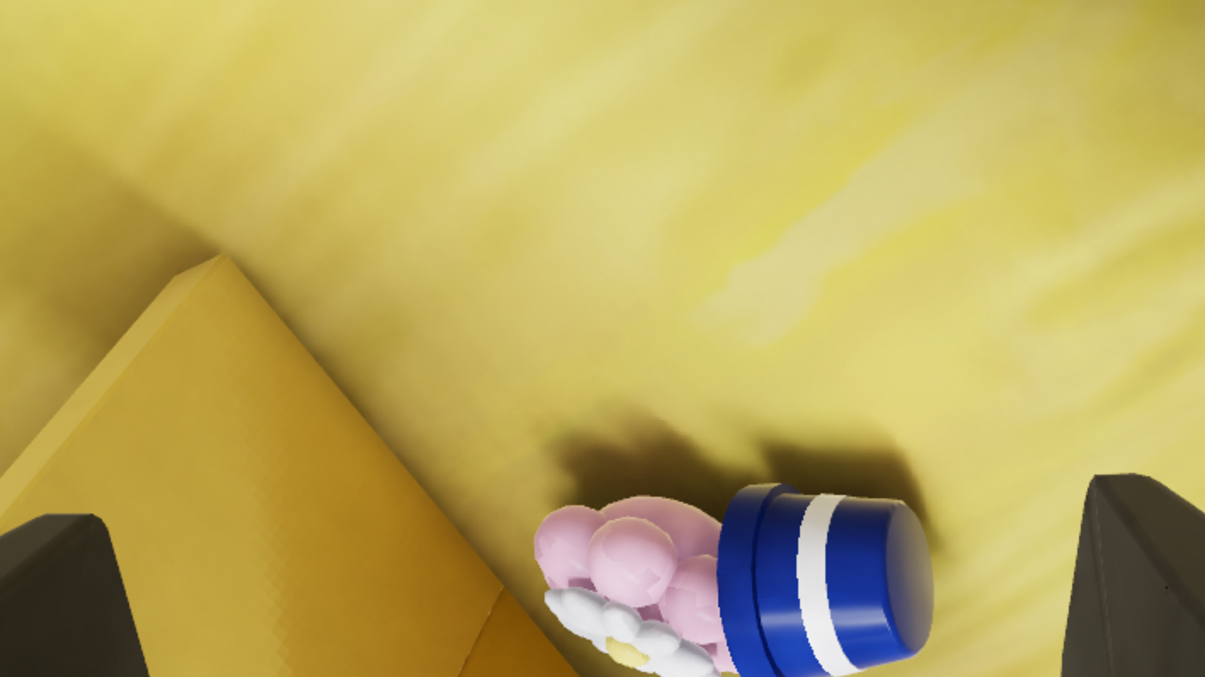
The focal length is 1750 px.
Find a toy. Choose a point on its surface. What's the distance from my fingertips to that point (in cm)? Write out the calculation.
Where the fingertips would meet: pixel (595, 600), depth ~ 8.8 cm
Toy: pixel (860, 579), depth ~ 17.6 cm
Forward = object depth - fingertip depth = 17.6 - 8.8 = 8.8 cm
Right of the fingertips ~ 1.9 cm
Down from the fingertips ~ 0.3 cm
Total distance = sqrt(forward**2 + right**2 + down**2) = sqrt(8.8**2 + 1.9**2 + 0.3**2) = 9.0 cm
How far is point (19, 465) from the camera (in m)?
0.17
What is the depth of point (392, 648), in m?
0.20
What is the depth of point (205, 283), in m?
0.19
